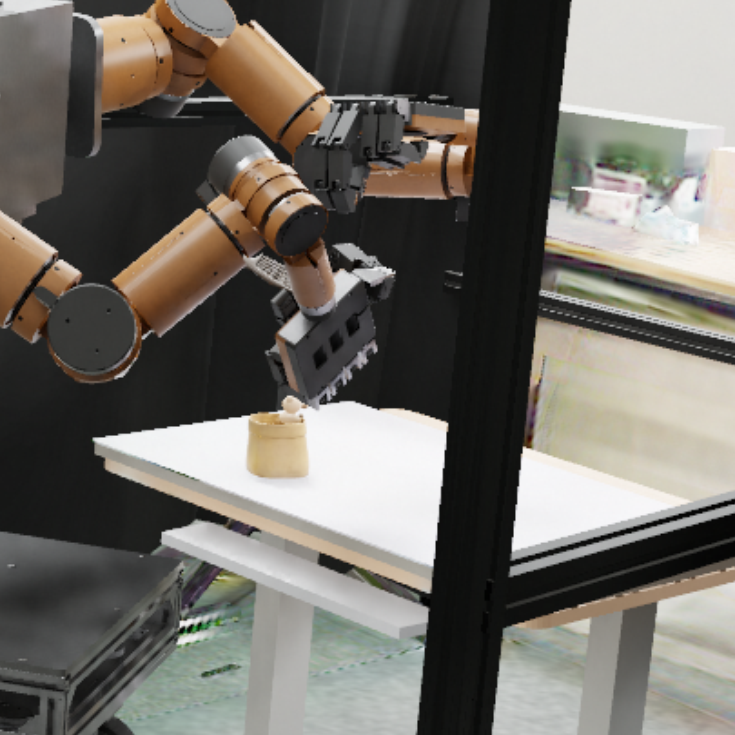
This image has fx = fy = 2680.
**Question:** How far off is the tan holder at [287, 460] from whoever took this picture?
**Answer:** 3.51 m

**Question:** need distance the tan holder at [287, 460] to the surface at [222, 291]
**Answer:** 1.61 m

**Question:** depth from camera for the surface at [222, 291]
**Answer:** 5.09 m

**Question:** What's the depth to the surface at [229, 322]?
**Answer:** 5.10 m

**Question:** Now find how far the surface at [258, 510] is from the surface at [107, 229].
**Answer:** 1.40 m

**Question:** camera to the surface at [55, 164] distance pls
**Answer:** 3.69 m

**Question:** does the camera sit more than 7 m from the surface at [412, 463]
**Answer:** no

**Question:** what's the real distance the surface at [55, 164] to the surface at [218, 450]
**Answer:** 0.46 m

